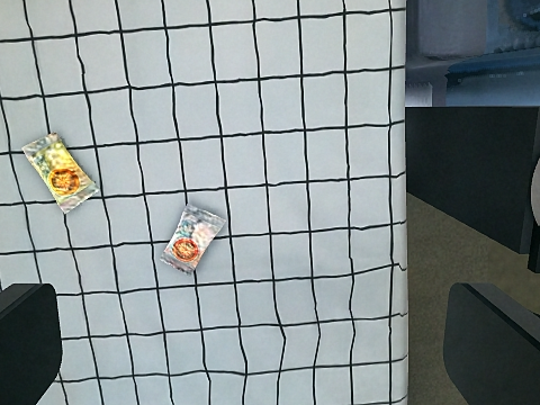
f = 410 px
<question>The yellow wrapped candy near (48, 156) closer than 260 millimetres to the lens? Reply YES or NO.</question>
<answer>NO</answer>
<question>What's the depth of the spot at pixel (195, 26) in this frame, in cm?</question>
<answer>Roughly 35.1 centimetres.</answer>
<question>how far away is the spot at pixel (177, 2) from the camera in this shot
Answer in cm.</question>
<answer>I'd say 34.6 centimetres.</answer>
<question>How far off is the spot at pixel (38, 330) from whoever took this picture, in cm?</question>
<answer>Maybe 8.2 centimetres.</answer>
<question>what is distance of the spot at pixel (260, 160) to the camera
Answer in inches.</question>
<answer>Maybe 14.9 inches.</answer>
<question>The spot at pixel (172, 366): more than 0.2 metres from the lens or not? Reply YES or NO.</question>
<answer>YES</answer>
